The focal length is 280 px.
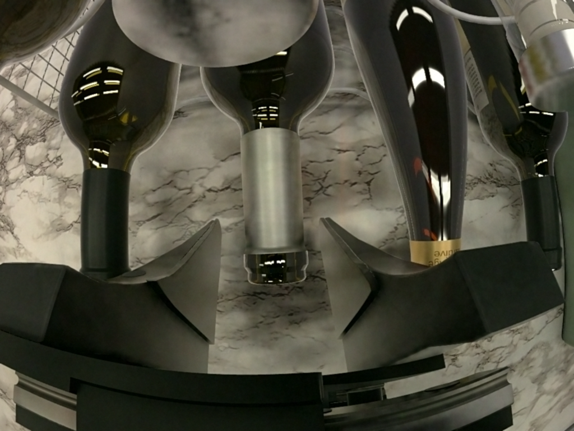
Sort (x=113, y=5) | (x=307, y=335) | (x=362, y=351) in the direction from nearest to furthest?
1. (x=113, y=5)
2. (x=362, y=351)
3. (x=307, y=335)

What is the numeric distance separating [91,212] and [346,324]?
12.7 cm

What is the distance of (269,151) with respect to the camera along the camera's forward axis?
117mm

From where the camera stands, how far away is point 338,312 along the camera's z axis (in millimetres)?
111

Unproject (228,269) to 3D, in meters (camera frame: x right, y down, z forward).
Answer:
(-0.037, 0.034, 0.170)

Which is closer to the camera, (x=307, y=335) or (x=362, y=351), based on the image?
(x=362, y=351)

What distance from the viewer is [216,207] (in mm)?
174

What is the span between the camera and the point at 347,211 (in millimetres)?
174

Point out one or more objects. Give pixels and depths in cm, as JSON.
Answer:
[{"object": "dark wine bottle", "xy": [269, 233], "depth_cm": 11.4}]

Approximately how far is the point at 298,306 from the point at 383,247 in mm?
67

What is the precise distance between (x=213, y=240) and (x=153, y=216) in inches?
2.81

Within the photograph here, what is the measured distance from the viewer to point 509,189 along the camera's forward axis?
178 millimetres

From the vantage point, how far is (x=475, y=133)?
18.3 cm

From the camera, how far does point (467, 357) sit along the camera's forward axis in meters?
0.16

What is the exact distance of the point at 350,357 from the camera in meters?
0.10

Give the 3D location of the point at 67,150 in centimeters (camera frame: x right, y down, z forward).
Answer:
(-18.8, -5.6, 17.9)

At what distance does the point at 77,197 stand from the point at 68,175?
0.079ft

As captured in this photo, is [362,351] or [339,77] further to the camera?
[339,77]
